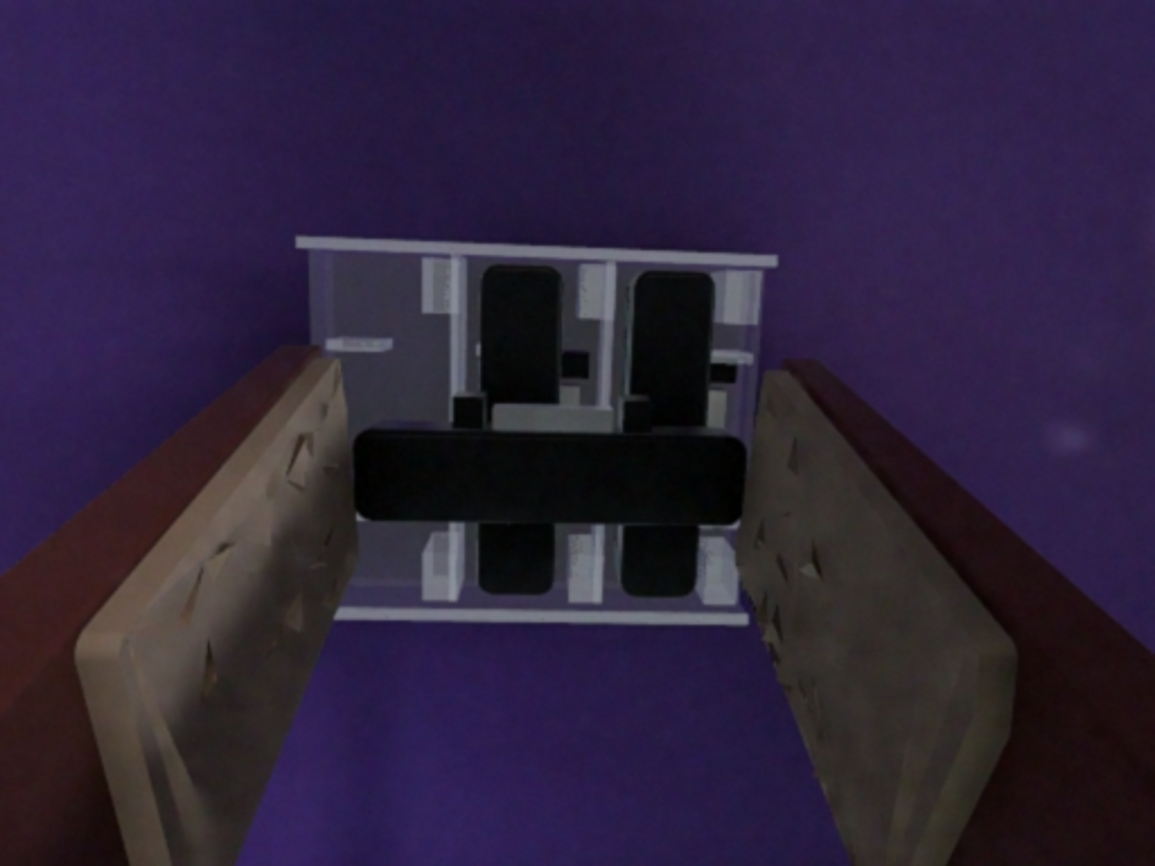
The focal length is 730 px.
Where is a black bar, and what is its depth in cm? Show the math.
Location: (693, 463)
Opposite edges: (352, 455), (746, 461)
Apparent size = √((746 − 352)² + (461 − 455)²) = 394 px
Physical size ≈ 3.9 cm
Distance = focal length × physical size ÷ apparent size = 730 × 3.9 ÷ 394 = 7.2 cm
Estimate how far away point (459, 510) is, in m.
0.07
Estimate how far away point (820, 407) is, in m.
0.06
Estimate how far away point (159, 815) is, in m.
0.04
